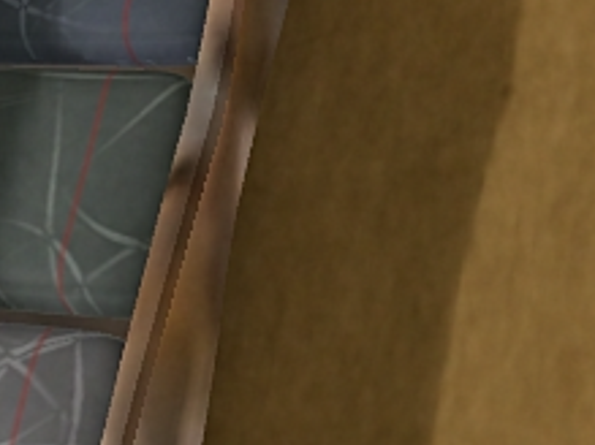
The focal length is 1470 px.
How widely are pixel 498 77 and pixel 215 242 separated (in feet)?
0.167

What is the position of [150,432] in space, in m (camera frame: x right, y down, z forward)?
(-0.020, 0.029, 0.201)

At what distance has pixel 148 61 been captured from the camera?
0.796 ft

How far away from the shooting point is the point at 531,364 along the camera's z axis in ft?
0.683

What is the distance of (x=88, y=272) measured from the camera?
0.722 feet

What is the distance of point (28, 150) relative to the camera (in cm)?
23.4

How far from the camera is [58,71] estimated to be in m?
0.240

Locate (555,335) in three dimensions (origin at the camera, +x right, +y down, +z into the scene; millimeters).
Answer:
(36, 16, 209)

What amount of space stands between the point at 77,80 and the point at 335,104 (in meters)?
0.042

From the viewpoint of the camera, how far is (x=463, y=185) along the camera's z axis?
0.736 feet

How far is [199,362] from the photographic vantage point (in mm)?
219

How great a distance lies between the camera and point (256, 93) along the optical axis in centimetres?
23.9

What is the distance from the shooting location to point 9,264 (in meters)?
0.225

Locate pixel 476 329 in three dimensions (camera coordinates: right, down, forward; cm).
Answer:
(2.6, 1.5, 21.3)

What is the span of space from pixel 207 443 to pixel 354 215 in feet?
0.137
